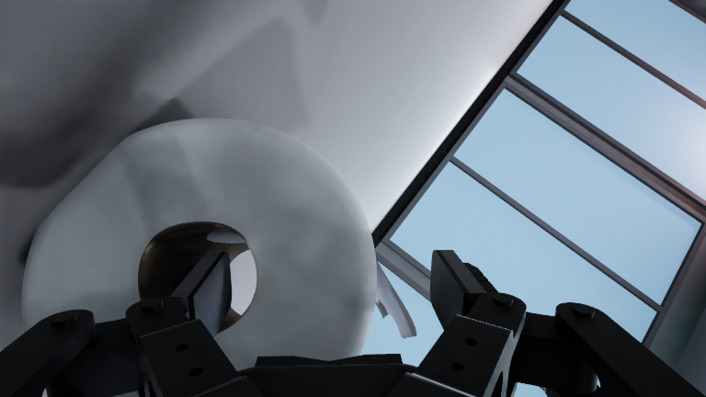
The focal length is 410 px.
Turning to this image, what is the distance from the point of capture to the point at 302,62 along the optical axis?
0.23 meters

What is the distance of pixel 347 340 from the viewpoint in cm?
13.2

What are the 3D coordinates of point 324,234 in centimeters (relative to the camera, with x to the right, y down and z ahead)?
(-1.0, 1.3, 14.0)

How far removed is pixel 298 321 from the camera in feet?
0.44

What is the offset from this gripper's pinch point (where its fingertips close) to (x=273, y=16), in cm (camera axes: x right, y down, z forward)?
(-2.6, -10.7, 2.1)

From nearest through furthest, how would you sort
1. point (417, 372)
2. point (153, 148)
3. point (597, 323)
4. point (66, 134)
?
point (417, 372) → point (597, 323) → point (66, 134) → point (153, 148)

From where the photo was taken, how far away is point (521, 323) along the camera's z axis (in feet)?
0.33

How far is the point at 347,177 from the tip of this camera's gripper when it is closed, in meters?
0.45

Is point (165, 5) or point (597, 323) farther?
point (165, 5)

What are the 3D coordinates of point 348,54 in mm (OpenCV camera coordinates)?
(-3, -99, 280)

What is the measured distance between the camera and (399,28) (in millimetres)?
338

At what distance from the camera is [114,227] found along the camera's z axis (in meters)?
0.14

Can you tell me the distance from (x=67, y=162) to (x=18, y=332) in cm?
8.9

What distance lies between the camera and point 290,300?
13.6cm

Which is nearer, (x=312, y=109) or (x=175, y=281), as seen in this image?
(x=175, y=281)

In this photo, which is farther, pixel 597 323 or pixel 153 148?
pixel 153 148

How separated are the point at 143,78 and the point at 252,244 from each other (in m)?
0.07

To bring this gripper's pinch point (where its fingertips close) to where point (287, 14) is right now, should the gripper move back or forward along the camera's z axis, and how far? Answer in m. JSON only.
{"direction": "forward", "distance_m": 0.029}

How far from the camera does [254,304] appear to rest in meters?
0.14

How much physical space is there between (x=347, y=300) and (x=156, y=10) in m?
0.11

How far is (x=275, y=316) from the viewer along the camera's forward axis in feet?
0.44

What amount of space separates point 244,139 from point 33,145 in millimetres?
61

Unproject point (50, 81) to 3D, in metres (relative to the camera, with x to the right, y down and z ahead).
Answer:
(-0.080, -0.031, 0.107)

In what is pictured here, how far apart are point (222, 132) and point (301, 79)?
10.5 centimetres

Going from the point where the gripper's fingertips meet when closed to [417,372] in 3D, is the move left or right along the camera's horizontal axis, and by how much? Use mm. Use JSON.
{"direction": "right", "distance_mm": 19}

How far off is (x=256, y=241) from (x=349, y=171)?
444 mm

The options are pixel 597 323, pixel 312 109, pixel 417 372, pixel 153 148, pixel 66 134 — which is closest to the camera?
pixel 417 372
